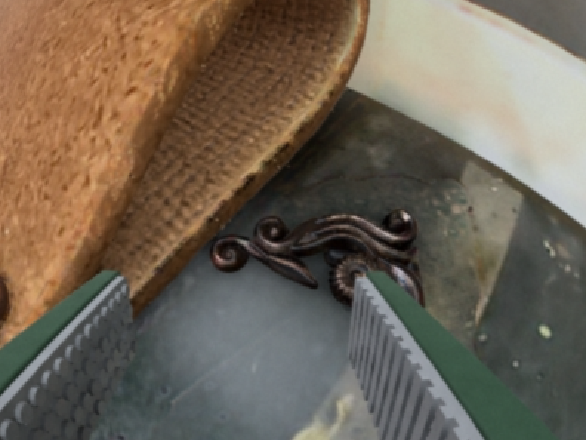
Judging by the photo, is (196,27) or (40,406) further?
(196,27)

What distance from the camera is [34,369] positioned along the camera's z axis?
3.9cm

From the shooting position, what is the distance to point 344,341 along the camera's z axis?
190mm

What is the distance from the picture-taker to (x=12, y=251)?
0.140 meters

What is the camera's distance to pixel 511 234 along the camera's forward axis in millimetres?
226

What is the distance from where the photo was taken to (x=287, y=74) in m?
0.268

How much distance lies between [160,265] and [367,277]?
141 millimetres

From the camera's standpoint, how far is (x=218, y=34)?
5.36 inches

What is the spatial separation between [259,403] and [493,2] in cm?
28.5

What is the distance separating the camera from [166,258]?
0.628ft

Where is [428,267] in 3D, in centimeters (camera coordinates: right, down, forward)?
(8.6, 2.9, 21.4)

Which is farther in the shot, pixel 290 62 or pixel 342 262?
pixel 290 62

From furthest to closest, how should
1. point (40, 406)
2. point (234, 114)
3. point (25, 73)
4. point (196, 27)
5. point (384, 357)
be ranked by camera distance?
point (234, 114)
point (25, 73)
point (196, 27)
point (384, 357)
point (40, 406)

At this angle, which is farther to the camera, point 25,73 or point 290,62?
point 290,62

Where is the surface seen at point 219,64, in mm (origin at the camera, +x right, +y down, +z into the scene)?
(-61, -135, 285)

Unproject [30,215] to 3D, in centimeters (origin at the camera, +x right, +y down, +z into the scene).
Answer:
(-12.8, -0.3, 14.2)

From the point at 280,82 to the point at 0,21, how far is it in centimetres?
26.0

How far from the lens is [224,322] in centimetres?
19.6

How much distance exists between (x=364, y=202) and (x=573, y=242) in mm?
176

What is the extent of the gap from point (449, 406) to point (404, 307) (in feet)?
0.092

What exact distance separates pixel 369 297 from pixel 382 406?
23mm

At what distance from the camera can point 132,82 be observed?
126mm

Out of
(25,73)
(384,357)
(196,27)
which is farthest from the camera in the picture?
(25,73)
